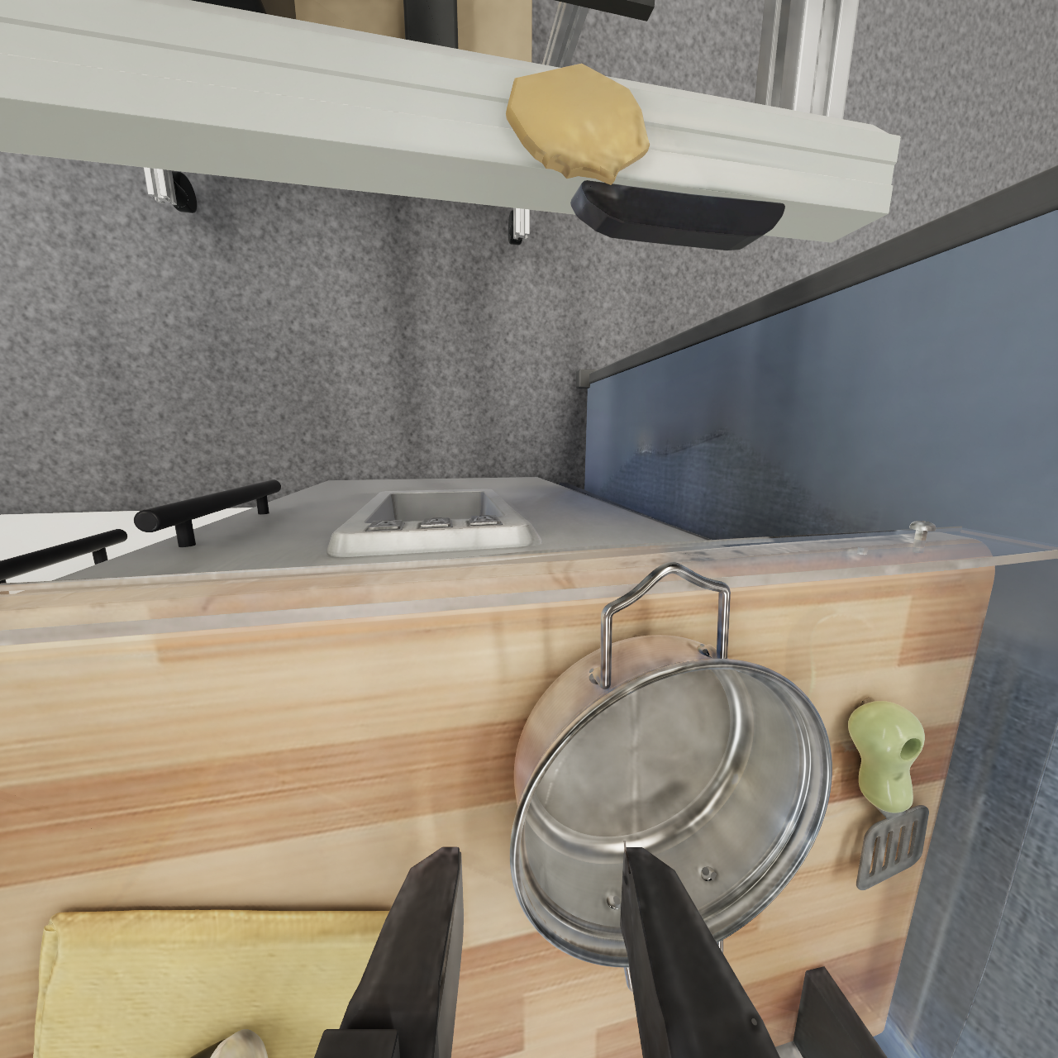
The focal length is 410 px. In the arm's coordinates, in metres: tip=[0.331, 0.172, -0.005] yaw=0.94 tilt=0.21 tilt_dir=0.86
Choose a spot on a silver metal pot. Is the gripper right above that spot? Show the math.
Silver metal pot: pixel (723, 735)
Going straight down, the gripper lands at: (519, 772)
Gap right in the image: about 0.075 m
Gap up in the image: about 0.000 m
Image right, in the arm's axes = (cos(yaw), sin(yaw)) = (cos(0.94), sin(0.94)) = (0.590, 0.808)
Image up, in the arm's axes = (-sin(yaw), cos(yaw)) = (-0.808, 0.590)
Move = gap right * image right + gap up * image up = 0.075 * (0.590, 0.808) + 0.000 * (-0.808, 0.590) = (0.044, 0.061) m
New position = tip + move = (0.331, 0.172) + (0.044, 0.061) = (0.375, 0.233) m
Length of the move = sqrt(0.044^2 + 0.061^2) = 0.075 m
Lined up (within 0.02 m)? 0.075 >= 0.02, so no
